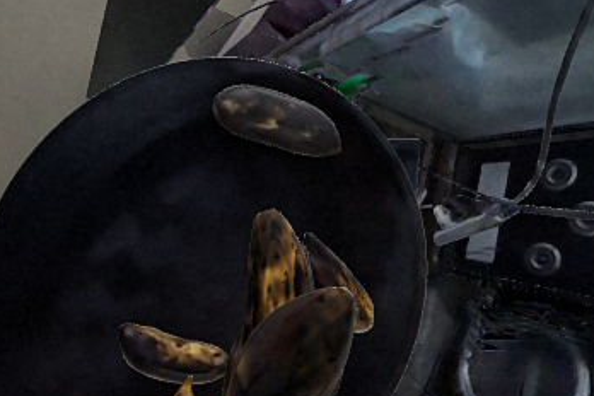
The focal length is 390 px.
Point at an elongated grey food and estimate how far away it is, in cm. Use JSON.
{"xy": [258, 113], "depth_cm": 23.5}
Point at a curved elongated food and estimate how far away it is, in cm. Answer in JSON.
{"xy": [133, 342], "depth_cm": 22.3}
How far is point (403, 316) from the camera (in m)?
0.314
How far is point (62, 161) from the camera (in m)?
0.211
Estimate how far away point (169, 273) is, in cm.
24.7
